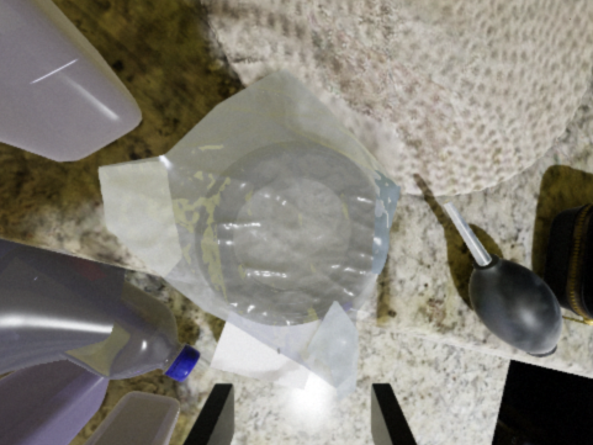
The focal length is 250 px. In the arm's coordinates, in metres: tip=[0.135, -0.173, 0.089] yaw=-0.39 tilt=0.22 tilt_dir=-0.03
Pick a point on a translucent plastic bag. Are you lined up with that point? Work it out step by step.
Translucent plastic bag: pixel (248, 221)
Going straight down, the gripper lands at: (289, 341)
Error right in the image ≈ -0.025 m
Error up in the image ≈ 0.075 m
Image right, in the arm's axes = (cos(yaw), sin(yaw)) = (cos(-0.39), sin(-0.39)) = (0.925, -0.380)
Image up, in the arm's axes = (-sin(yaw), cos(yaw)) = (0.380, 0.925)
Move = error right × image right + error up × image up = -0.025 × (0.925, -0.380) + 0.075 × (0.380, 0.925) = (0.005, 0.079) m
Goal = tip + move = (0.135, -0.173) + (0.005, 0.079) = (0.140, -0.094) m
Distance to move = √(0.005² + 0.079²) = 0.079 m
Lined up (within 0.02 m)? 0.079 ≥ 0.02, so no
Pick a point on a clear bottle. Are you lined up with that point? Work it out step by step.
Clear bottle: pixel (148, 348)
Going straight down, the gripper lands at: (289, 341)
Error right in the image ≈ -0.115 m
Error up in the image ≈ -0.035 m
Image right, in the arm's axes = (cos(yaw), sin(yaw)) = (cos(-0.39), sin(-0.39)) = (0.925, -0.380)
Image up, in the arm's axes = (-sin(yaw), cos(yaw)) = (0.380, 0.925)
Move = error right × image right + error up × image up = -0.115 × (0.925, -0.380) + (-0.035) × (0.380, 0.925) = (-0.120, 0.011) m
Goal = tip + move = (0.135, -0.173) + (-0.120, 0.011) = (0.015, -0.162) m
Distance to move = √((-0.120)² + 0.011²) = 0.121 m
Lined up (within 0.02 m)? 0.121 ≥ 0.02, so no
